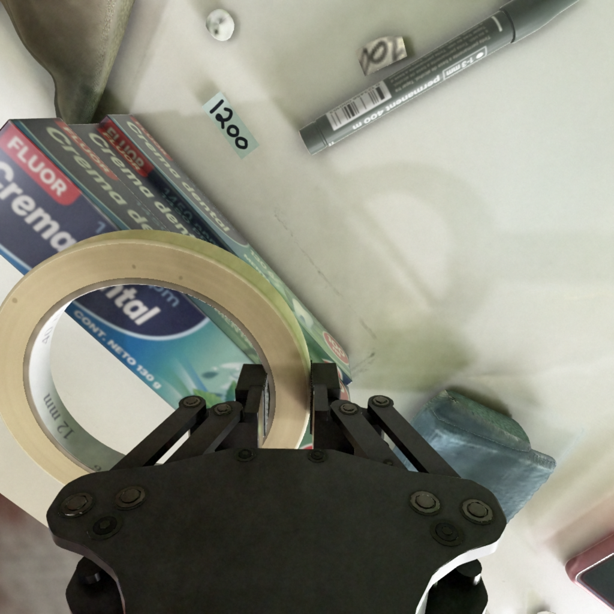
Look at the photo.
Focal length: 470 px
The approach-axis offset between the TCP and the dark grey marker at <399, 92> is ten centimetres.
Looking down the gripper's axis, the fingertips are behind the blue green toothpaste box at <160, 160> by ten centimetres.
Centering the tool tip on the handwritten label at <376, 57> calls for a sideways translation of four centimetres to the right.
Judging by eye, the price label at <235, 129> is twenty-five centimetres from the camera.
The Euclidean distance from the gripper fingertips to the small white scrap is seventeen centimetres.
Compared with the fingertips, the dark grey marker at <399, 92> sits off to the side by five centimetres to the right.
The distance between the camera and the handwritten label at <376, 57> comes out to twenty-three centimetres.
The left/right displacement of the price label at <235, 129> relative to the tool tip is three centimetres to the left.
